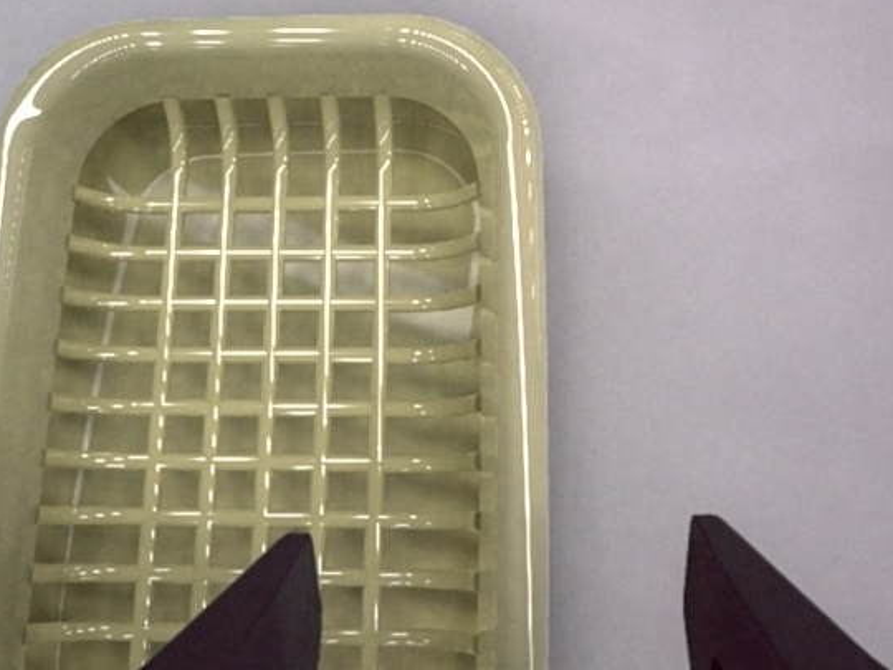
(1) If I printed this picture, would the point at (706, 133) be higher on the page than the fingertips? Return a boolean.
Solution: True.
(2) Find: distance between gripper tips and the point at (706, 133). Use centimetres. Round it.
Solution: Around 10 cm, I'd say.
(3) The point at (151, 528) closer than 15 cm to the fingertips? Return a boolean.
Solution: true
